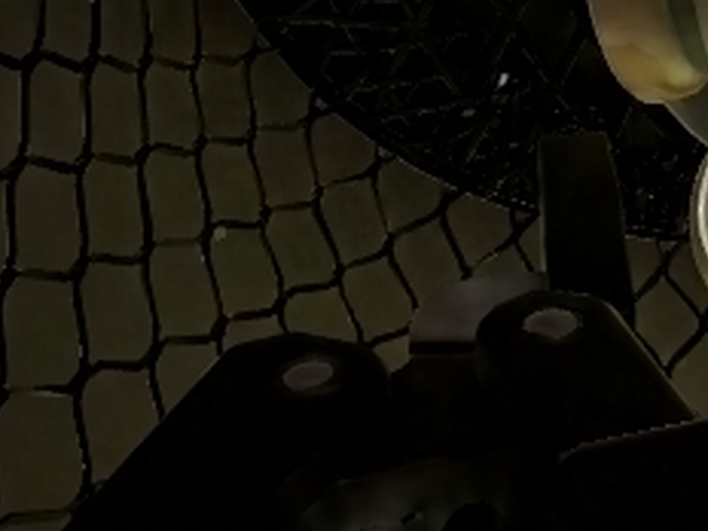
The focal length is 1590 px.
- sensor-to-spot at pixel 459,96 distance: 193mm.
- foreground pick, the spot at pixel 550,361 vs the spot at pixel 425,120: The spot at pixel 550,361.
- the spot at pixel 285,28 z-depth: 193mm.
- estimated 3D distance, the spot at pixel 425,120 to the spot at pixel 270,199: 23mm.
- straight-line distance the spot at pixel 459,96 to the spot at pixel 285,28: 22mm.
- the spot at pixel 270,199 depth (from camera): 208mm.
